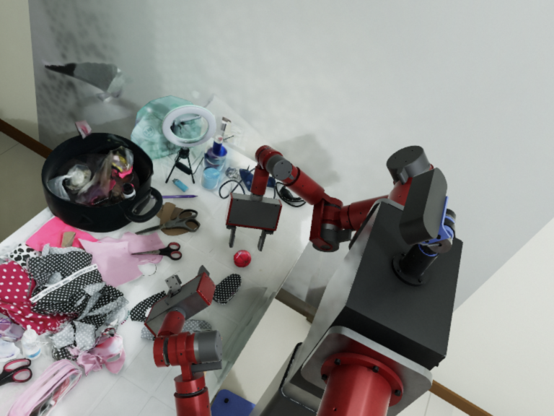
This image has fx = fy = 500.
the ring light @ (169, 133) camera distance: 151 centimetres
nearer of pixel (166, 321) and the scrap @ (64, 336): pixel (166, 321)
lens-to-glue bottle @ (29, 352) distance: 115 centimetres
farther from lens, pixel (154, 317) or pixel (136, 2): pixel (136, 2)
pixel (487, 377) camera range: 206 centimetres
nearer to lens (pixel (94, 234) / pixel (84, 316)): pixel (84, 316)
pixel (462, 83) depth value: 140 centimetres
